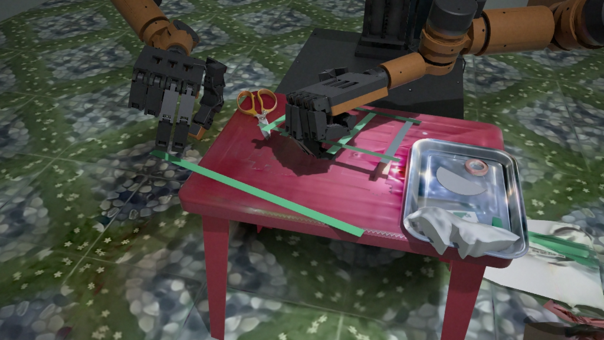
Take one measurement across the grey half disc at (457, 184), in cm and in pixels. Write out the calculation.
Real span ≈ 8.7 cm
Endpoints: (436, 174), (477, 194)
Span in pixels = √((477 - 436)² + (194 - 174)²) = 46 px
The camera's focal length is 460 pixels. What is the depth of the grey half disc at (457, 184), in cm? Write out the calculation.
Distance = focal length × real span / span in pixels = 460 × 8.7 / 46 = 87.0 cm
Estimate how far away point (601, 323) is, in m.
1.07
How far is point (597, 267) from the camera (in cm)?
132.1
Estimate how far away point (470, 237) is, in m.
0.72
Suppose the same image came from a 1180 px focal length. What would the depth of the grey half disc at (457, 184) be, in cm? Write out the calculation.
Distance = focal length × real span / span in pixels = 1180 × 8.7 / 46 = 223.2 cm
